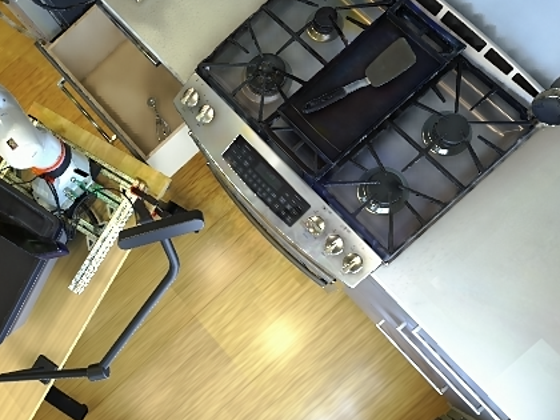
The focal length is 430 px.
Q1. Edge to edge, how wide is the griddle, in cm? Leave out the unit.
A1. 22.0

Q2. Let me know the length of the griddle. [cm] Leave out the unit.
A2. 53.0

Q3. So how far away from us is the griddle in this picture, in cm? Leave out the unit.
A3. 112.8

